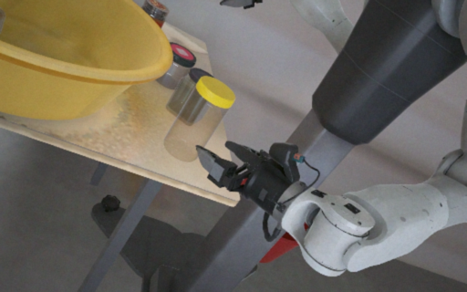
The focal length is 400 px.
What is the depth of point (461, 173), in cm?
68.4
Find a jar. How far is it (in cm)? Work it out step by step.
Location: (201, 121)
Edges: (176, 116), (210, 138)
Size in the image = √((210 − 176)² + (138 − 116)²) = 40 px
Actual size ≈ 7.3 cm
Distance = focal length × actual size ÷ size in the image = 400 × 7.3 ÷ 40 = 73.0 cm
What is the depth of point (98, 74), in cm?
53.3
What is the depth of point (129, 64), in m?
0.788
